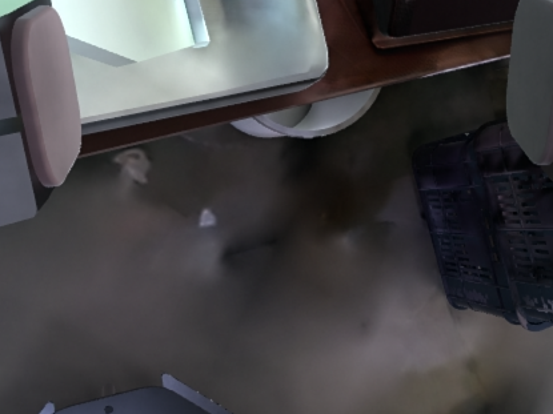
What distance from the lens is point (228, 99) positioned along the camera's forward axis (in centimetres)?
53.3

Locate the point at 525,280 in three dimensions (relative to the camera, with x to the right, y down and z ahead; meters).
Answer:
(0.447, 0.131, 1.154)

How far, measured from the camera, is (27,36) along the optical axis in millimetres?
110

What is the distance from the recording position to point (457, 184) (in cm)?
128.6

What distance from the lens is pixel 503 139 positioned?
1098mm

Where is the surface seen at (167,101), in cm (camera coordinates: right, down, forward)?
(-7.9, -7.7, 48.5)

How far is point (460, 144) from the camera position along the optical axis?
4.151 feet

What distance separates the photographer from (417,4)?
23.83 inches

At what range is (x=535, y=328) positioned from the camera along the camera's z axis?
120.1cm

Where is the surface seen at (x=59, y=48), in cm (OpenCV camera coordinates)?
(-4.1, -3.0, 12.9)

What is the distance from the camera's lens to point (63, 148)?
0.414ft

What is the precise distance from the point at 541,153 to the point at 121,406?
1.015m

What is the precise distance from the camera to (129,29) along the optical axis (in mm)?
359
